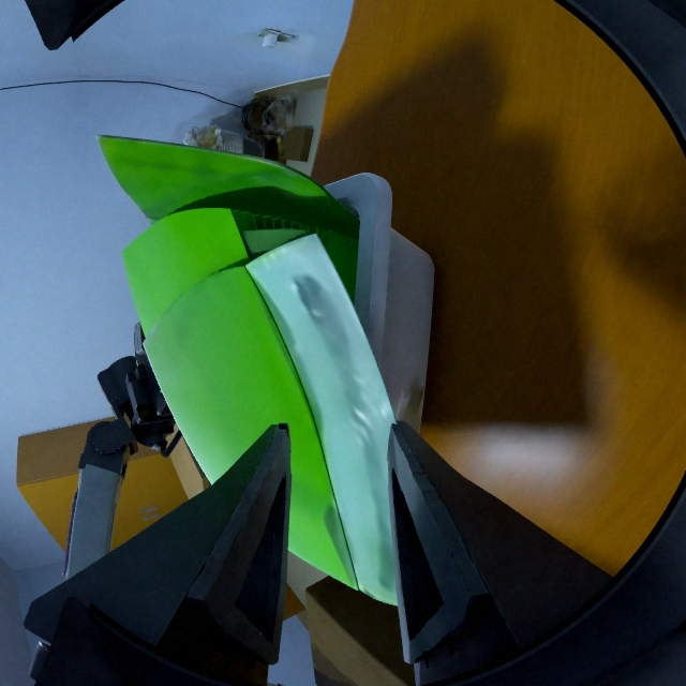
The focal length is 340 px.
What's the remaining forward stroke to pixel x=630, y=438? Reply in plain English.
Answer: Pixel x=630, y=438: 13 mm.
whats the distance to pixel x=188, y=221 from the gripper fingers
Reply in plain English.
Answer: Distance is 129 mm.
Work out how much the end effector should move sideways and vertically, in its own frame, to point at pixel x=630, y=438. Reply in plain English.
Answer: Shift 149 mm right and 33 mm down.
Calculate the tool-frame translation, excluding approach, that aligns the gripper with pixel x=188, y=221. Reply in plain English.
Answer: Move 75 mm left and 51 mm up.
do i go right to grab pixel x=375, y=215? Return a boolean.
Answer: True
